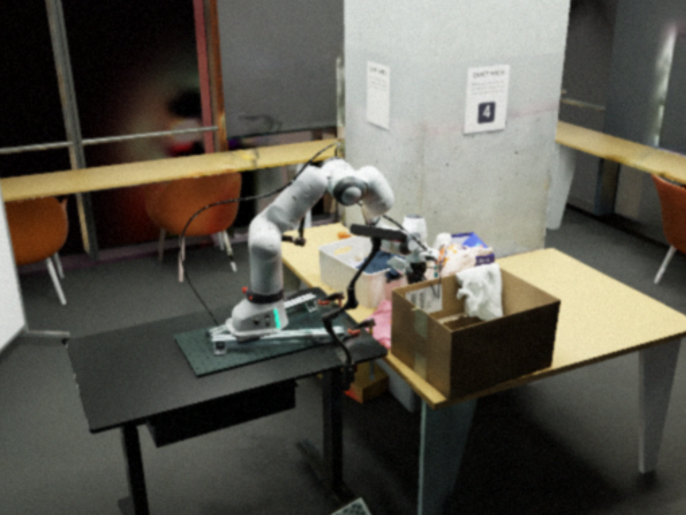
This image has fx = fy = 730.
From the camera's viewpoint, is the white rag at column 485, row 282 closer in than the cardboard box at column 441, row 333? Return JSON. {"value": false}
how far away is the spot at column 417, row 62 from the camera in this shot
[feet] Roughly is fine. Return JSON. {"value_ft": 10}
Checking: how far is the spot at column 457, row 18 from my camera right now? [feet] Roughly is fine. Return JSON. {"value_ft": 10}
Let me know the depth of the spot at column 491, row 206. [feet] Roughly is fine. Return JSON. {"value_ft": 11}
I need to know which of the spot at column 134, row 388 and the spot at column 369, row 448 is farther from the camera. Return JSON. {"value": "spot at column 369, row 448"}
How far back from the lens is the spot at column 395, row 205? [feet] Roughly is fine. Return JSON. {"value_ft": 11}
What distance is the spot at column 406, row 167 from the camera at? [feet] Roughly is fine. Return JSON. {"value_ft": 11}
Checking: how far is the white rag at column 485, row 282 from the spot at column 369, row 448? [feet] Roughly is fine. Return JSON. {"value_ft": 4}
